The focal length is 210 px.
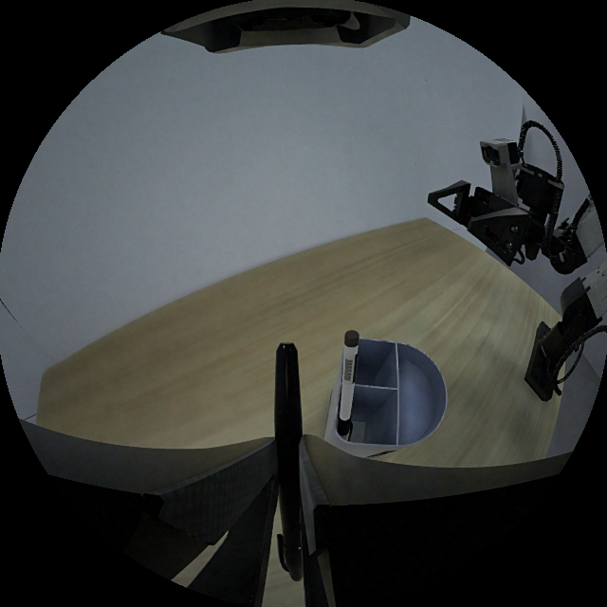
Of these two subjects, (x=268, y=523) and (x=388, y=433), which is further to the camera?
(x=388, y=433)

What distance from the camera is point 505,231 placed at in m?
0.151

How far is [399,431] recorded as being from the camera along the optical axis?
121mm

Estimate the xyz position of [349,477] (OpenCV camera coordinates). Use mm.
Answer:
(5, 18, 17)

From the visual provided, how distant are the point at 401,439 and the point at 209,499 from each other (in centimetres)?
15.1

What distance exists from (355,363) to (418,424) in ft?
0.264

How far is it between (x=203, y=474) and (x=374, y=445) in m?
0.122

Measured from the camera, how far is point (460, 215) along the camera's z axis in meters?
0.235

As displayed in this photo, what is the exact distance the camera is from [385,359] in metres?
0.173

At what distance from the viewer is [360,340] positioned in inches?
6.32

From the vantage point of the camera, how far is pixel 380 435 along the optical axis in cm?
13.4

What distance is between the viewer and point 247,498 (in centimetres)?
2.2

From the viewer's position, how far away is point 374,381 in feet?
0.659

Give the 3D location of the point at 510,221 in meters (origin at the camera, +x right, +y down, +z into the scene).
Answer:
(0.215, -0.085, 0.132)

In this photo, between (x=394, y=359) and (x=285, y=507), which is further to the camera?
(x=394, y=359)

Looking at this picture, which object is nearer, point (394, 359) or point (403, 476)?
point (403, 476)

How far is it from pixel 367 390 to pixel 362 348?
0.041 meters
